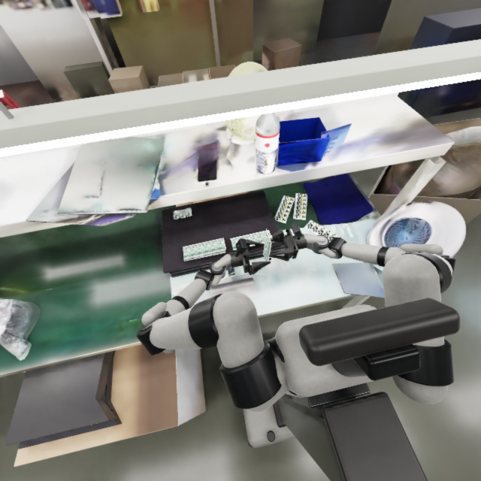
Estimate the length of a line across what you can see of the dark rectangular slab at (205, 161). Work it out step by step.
Actual span ≈ 6.9 cm
Opposite edges: (197, 161), (217, 161)
Span in the image = 217 − 197 = 20 px
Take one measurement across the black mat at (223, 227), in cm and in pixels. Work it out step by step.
Actual span ≈ 54.9 cm
Opposite edges: (162, 241), (273, 217)
Span in the image = √((273 − 162)² + (241 − 217)²) = 114 px
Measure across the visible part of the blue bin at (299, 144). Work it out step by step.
Actual span ≈ 14.7 cm
Opposite edges: (311, 118), (316, 161)
Span in the image = √((316 − 311)² + (161 − 118)²) = 43 px
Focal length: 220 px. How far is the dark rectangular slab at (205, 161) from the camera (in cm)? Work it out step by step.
Depth = focal length × actual span / span in the image = 220 × 6.9 / 20 = 75.9 cm
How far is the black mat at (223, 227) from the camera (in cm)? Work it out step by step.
Depth = focal length × actual span / span in the image = 220 × 54.9 / 114 = 105.9 cm
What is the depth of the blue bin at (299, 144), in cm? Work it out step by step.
Depth = focal length × actual span / span in the image = 220 × 14.7 / 43 = 75.2 cm
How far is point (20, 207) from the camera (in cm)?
72.0
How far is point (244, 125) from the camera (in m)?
0.738
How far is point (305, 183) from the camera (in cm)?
130.1
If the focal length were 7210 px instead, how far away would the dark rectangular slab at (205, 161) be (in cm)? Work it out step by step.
Depth = focal length × actual span / span in the image = 7210 × 6.9 / 20 = 2487.4 cm
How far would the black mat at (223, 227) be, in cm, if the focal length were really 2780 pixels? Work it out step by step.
Depth = focal length × actual span / span in the image = 2780 × 54.9 / 114 = 1338.8 cm
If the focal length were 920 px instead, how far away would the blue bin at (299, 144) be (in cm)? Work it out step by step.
Depth = focal length × actual span / span in the image = 920 × 14.7 / 43 = 314.5 cm
